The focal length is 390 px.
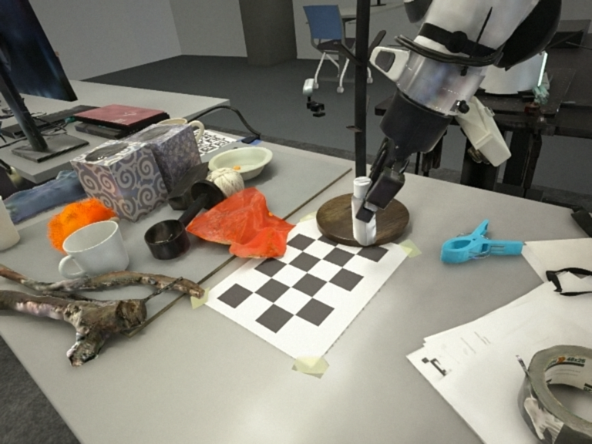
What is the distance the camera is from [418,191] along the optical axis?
0.803 m

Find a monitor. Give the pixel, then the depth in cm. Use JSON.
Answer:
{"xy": [19, 19], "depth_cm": 99.6}

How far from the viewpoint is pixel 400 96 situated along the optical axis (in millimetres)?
452

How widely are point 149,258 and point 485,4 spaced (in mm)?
603

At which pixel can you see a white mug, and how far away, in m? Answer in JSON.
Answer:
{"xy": [107, 247], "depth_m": 0.617}

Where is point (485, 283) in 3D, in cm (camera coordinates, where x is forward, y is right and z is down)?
(56.0, 27.4, 8.9)

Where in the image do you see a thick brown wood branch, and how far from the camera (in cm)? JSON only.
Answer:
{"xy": [100, 327], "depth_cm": 51.6}

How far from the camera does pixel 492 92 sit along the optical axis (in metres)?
0.990

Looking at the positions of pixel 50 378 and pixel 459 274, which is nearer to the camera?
pixel 50 378

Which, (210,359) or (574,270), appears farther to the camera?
(574,270)

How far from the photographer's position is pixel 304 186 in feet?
2.807

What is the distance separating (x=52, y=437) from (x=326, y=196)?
3.843 feet

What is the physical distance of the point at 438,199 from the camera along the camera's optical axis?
30.28 inches

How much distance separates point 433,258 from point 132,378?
0.464m

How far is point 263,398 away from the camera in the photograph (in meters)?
0.441

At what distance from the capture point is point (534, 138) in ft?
2.836

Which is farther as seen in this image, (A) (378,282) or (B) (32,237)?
(B) (32,237)

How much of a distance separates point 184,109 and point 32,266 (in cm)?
98.9

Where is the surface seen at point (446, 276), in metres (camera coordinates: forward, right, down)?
(0.580, 0.226, 0.081)

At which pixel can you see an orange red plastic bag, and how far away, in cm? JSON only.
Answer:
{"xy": [256, 223], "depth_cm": 71.6}

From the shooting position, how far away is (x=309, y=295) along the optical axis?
1.873ft
